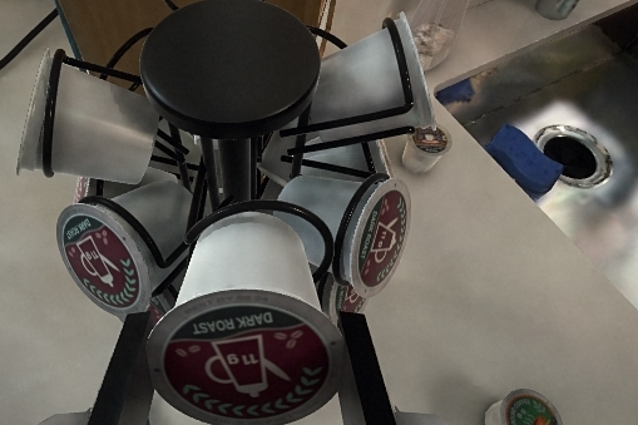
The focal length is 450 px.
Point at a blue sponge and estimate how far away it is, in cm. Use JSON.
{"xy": [524, 161], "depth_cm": 73.5}
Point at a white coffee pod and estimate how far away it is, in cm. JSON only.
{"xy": [242, 362], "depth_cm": 11.0}
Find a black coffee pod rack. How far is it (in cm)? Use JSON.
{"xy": [255, 85], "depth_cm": 15.5}
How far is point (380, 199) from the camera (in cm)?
17.4
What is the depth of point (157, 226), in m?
0.18
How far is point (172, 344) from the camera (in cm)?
10.8
